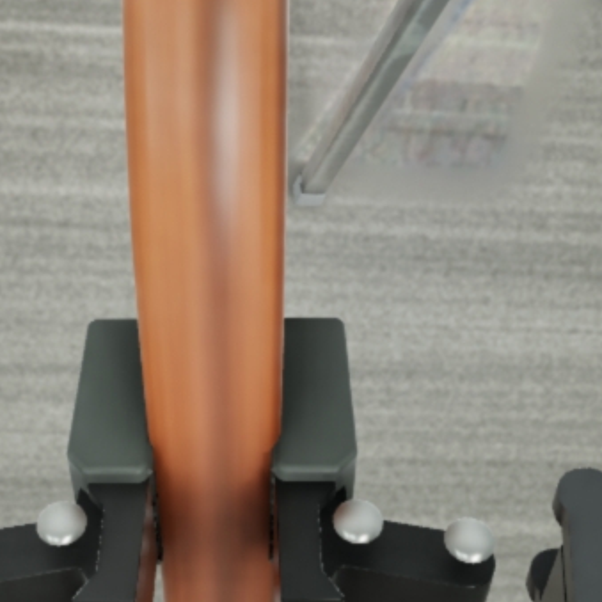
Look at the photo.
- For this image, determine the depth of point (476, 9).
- Approx. 47.8 inches
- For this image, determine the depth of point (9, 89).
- Approx. 46.1 inches
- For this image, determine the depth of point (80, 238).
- Approx. 47.5 inches
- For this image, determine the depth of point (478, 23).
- Approx. 47.9 inches
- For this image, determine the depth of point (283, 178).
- Approx. 3.5 inches
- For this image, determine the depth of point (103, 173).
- Approx. 47.1 inches
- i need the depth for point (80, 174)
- Approx. 47.0 inches
